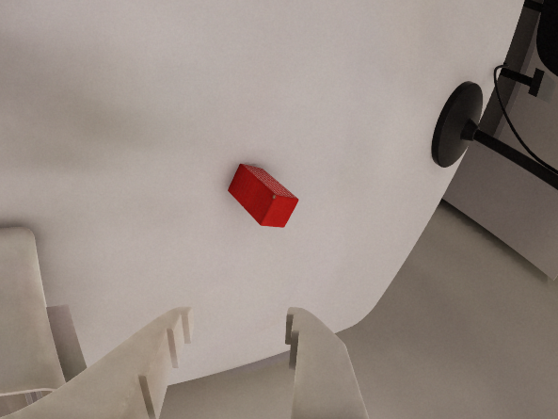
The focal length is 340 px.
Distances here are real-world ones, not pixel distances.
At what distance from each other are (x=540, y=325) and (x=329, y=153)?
1225mm

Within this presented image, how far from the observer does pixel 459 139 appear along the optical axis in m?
0.358

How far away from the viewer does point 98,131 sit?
0.146 metres

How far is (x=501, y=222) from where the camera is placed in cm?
162.6

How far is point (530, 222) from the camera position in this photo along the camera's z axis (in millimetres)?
1498

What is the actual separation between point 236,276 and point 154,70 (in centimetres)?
17.6

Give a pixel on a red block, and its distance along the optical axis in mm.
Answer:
[248,191], 201 mm

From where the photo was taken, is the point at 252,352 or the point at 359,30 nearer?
the point at 359,30

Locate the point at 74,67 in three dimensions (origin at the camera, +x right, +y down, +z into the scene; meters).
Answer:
(-0.089, -0.063, 0.123)

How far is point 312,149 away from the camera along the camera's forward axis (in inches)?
9.56

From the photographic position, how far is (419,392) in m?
0.497

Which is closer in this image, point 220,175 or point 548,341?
point 220,175

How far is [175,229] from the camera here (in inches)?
8.23

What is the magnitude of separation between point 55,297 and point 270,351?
28.3 cm

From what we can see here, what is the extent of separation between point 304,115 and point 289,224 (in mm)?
93

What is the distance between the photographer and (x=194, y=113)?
173 millimetres

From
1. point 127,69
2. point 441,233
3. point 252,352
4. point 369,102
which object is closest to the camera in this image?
point 127,69

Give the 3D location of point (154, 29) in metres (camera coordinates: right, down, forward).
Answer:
(-0.056, -0.083, 0.135)
